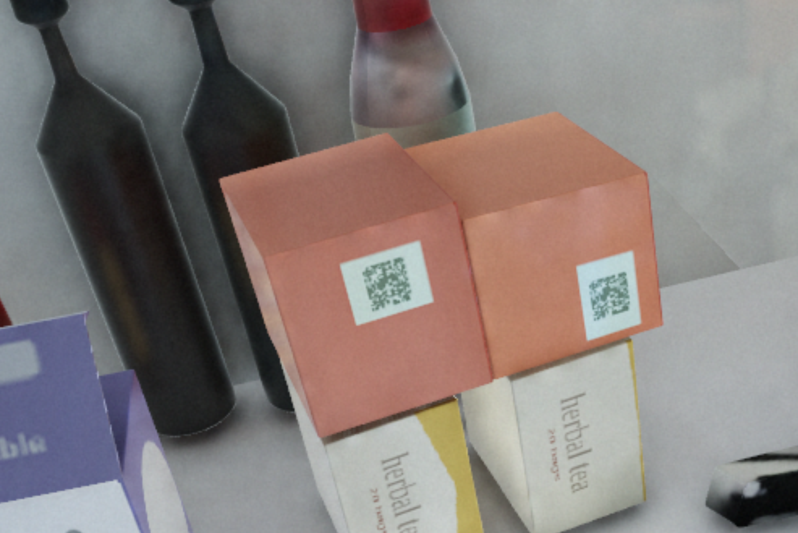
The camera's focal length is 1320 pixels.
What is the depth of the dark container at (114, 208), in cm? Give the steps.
Physical size ≈ 4.9 cm
Edges: (66, 226), (166, 191)
Apparent size = √((166 − 66)² + (226 − 191)²) = 106 px
Depth = focal length × physical size ÷ apparent size = 1320 × 4.9 ÷ 106 = 61.0 cm
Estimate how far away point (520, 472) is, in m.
0.568
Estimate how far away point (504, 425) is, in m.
0.569
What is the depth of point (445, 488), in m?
0.552
